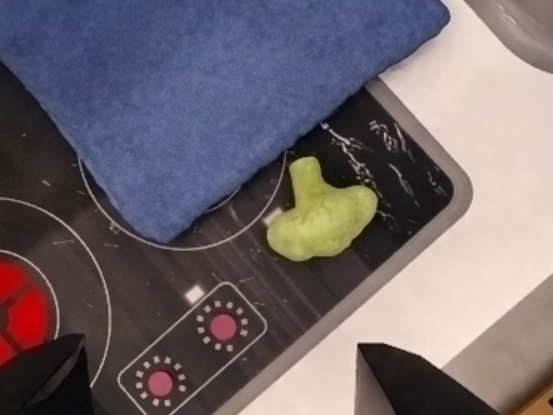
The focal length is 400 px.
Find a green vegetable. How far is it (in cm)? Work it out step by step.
Location: (313, 230)
Opposite edges: (292, 260), (334, 186)
Size in the image = sqrt((334 - 292)^2 + (260 - 186)^2) = 85 px
Physical size ≈ 3.2 cm
Depth = focal length * physical size / size in the image = 400 * 3.2 / 85 = 15.1 cm
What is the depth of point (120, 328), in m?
0.176
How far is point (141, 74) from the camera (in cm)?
16.3
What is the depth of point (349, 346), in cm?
17.6
